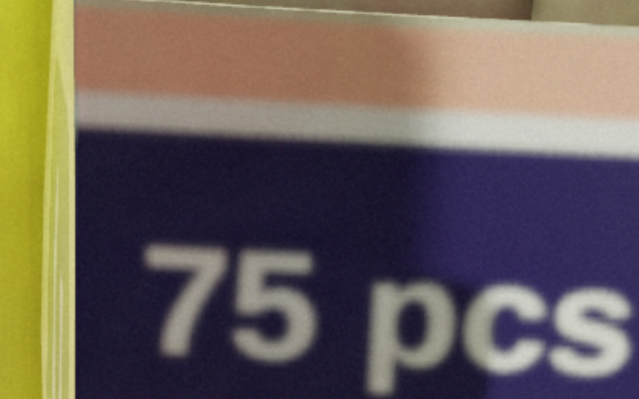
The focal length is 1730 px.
the point at (x=225, y=240) depth (from camera)	14 centimetres
depth at the point at (x=295, y=168)	14 centimetres
the point at (x=581, y=372) to the point at (x=303, y=68) straight line	3 centimetres
Euclidean the point at (x=627, y=85)–the point at (x=225, y=240)	3 centimetres
the point at (x=581, y=372) observed depth	14 centimetres
